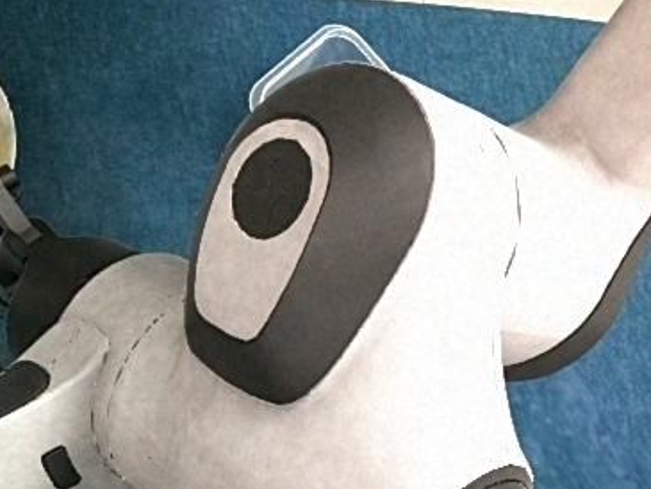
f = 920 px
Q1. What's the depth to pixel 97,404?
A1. 336 millimetres.

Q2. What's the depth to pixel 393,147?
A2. 271 millimetres.

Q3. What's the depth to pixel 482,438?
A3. 271 millimetres.

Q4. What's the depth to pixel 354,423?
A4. 270 millimetres.

